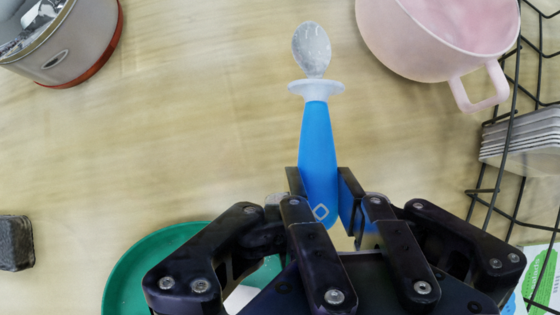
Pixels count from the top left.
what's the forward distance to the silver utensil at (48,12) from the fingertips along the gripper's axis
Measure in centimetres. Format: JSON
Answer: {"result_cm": 7.6}
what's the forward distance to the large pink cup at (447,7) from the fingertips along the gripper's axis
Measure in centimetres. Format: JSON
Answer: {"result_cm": 12.5}
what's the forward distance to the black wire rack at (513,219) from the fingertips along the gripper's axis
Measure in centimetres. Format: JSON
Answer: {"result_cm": 3.9}
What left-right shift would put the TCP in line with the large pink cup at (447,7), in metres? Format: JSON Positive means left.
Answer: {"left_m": -0.150}
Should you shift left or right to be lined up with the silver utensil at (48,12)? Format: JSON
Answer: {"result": "left"}
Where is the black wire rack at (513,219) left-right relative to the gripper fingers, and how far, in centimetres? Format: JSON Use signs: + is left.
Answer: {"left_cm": -21.6}
